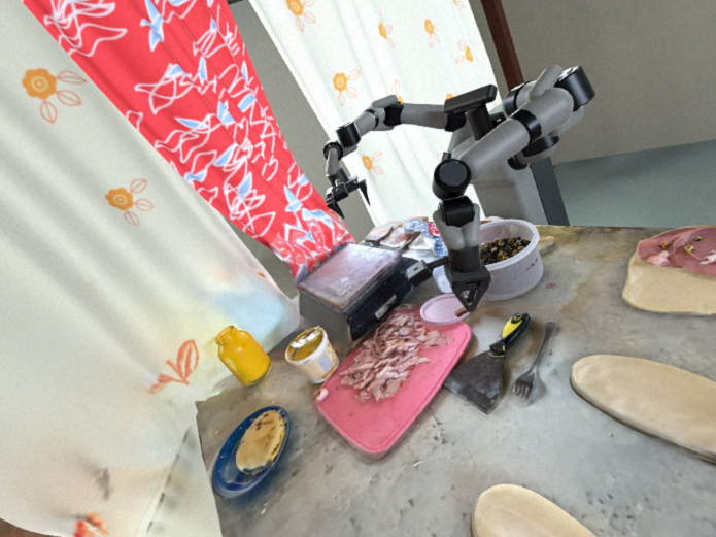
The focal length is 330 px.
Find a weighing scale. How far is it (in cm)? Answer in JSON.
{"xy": [336, 272], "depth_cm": 101.4}
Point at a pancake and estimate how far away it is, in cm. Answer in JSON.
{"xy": [261, 436], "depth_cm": 70.5}
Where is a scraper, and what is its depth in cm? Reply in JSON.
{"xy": [471, 379], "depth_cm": 60.5}
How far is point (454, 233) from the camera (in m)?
0.596
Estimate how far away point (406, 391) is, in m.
0.650
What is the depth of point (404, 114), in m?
1.118
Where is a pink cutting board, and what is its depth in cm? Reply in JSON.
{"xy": [372, 427], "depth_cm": 61.9}
